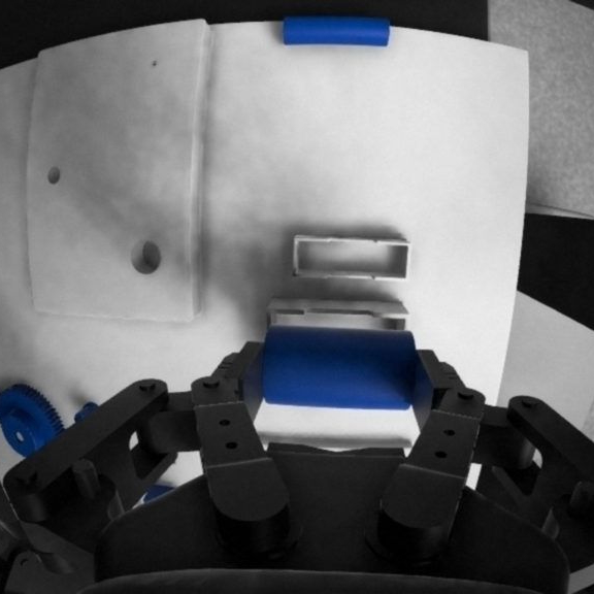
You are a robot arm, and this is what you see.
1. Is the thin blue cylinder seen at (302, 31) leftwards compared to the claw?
Yes
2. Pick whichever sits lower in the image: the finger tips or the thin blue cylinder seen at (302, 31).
The finger tips
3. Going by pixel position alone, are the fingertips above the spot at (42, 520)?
Yes
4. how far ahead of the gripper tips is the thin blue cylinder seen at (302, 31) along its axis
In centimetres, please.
Approx. 3.6 centimetres
